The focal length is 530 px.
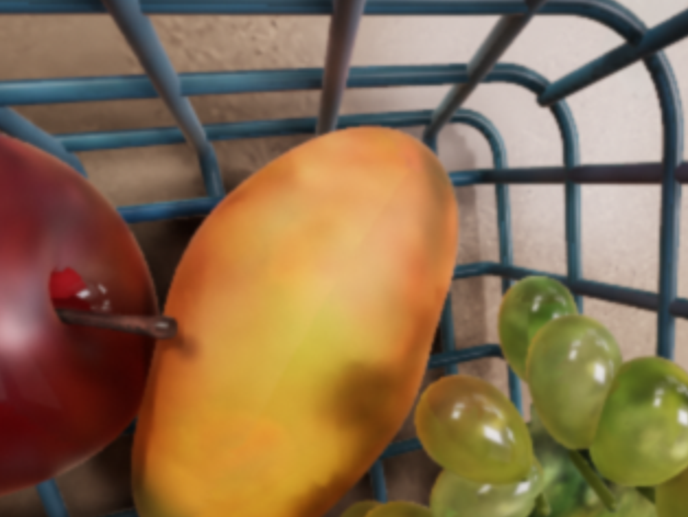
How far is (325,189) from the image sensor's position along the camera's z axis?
0.351 ft

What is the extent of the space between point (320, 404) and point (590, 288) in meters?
0.072

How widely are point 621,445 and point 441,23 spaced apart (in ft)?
0.417

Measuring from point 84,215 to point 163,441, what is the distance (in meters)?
0.045

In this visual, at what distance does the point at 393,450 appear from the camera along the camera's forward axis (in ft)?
0.552

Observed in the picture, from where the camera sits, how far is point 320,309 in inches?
4.08

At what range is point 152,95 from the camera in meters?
0.113

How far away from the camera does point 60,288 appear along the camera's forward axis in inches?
4.60

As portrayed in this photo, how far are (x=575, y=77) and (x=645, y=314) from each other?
4.42 inches

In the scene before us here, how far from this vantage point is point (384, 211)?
108 millimetres

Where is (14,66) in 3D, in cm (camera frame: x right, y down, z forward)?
(-7.1, -4.1, 14.9)

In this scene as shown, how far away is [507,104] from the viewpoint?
0.163 m

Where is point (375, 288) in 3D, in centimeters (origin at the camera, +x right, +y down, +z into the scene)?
(0.7, 0.7, 10.7)

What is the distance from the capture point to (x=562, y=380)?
3.11 inches
